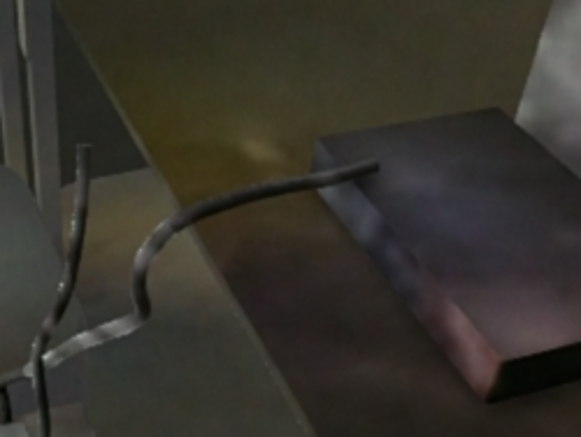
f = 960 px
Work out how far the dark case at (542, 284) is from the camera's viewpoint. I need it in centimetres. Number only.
56.1
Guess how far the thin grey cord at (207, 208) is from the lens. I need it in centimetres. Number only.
54.8
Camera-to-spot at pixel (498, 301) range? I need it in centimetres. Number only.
54.5
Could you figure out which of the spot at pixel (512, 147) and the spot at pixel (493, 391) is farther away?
spot at pixel (512, 147)
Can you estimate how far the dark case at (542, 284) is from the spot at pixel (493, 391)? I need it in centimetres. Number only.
7.5
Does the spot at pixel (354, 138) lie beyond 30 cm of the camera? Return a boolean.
True
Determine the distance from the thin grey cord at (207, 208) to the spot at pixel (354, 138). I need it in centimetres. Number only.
15.5
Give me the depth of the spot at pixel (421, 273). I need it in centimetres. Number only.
56.5
